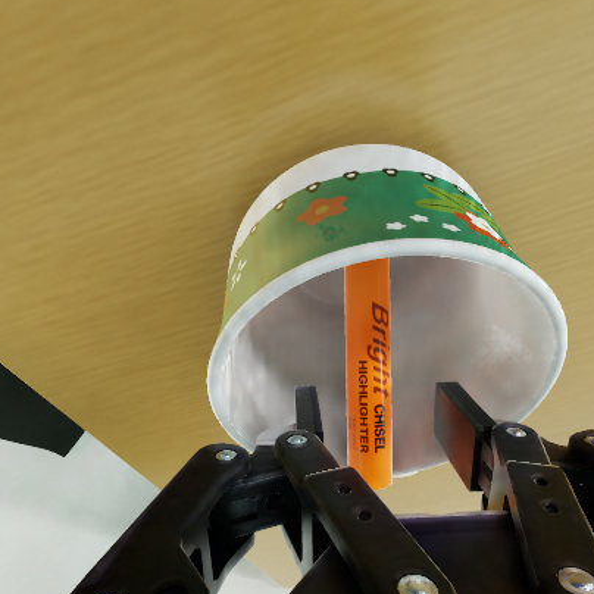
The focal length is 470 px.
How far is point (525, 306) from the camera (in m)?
0.156
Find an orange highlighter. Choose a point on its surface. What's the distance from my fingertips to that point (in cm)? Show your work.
Where the fingertips would meet: pixel (373, 407), depth ≈ 17.3 cm
Orange highlighter: pixel (365, 421), depth ≈ 18.1 cm
Forward = object depth − fingertip depth = 18.1 − 17.3 = 0.8 cm
Right of the fingertips ≈ -0.2 cm
Down from the fingertips ≈ 0.6 cm
Distance = √(forward² + right² + down²) = √(0.8² + (-0.2)² + 0.6²) = 1.0 cm
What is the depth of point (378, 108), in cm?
17.8
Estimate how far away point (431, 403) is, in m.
0.208
